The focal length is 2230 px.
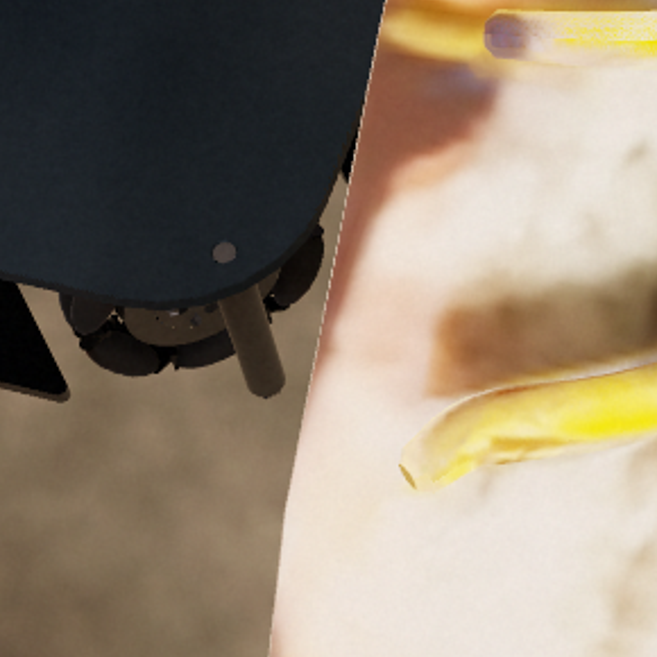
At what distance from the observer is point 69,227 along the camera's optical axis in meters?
1.036

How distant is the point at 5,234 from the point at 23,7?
0.447 feet

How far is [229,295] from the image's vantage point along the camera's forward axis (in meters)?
1.013

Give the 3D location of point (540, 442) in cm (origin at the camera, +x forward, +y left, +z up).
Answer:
(31.8, -3.0, -1.6)

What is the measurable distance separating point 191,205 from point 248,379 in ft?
0.362

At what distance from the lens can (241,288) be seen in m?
1.011

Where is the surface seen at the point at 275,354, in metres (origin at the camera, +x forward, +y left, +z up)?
(1.090, 0.026, -0.013)

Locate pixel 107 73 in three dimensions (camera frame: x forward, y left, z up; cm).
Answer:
(108.0, 10.7, 12.4)

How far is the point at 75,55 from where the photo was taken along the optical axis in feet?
3.572

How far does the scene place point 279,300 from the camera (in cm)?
125.3

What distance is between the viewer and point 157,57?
108.1 centimetres

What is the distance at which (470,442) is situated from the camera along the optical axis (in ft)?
1.043

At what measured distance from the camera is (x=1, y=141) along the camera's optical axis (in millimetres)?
1068

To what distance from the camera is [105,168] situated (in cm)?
105.1
